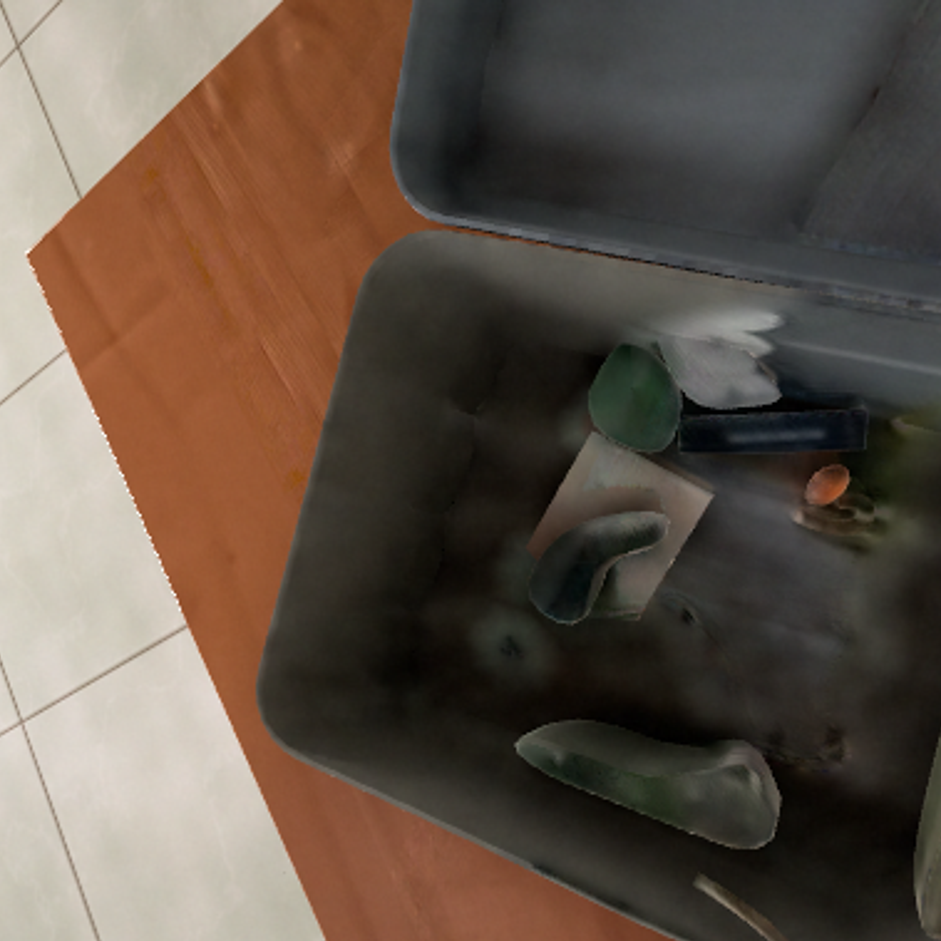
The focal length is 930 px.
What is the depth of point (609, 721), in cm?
26.4
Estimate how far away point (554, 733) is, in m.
0.23
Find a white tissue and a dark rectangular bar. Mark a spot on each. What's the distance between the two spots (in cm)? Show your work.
White tissue: pixel (731, 381), depth ≈ 23.0 cm
Dark rectangular bar: pixel (748, 438), depth ≈ 23.3 cm
Difference in the image plane ≈ 1.5 cm
Depth difference = 23.3 - 23.0 = 0.3 cm
Total distance = sqrt(difference in the image plane^2 + depth difference^2) = sqrt(1.5^2 + 0.3^2) = 1.5 cm
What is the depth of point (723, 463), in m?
0.24
